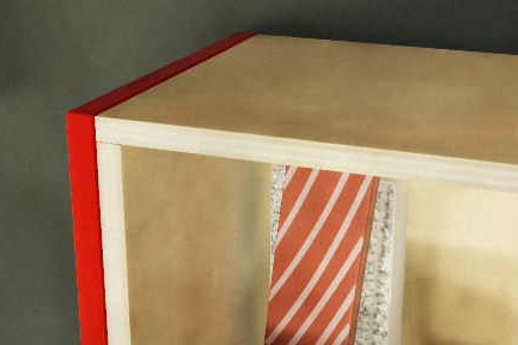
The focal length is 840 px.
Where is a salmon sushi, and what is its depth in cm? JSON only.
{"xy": [333, 288], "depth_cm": 22.5}
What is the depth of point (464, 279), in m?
0.245
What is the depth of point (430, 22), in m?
0.243
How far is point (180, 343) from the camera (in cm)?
20.4
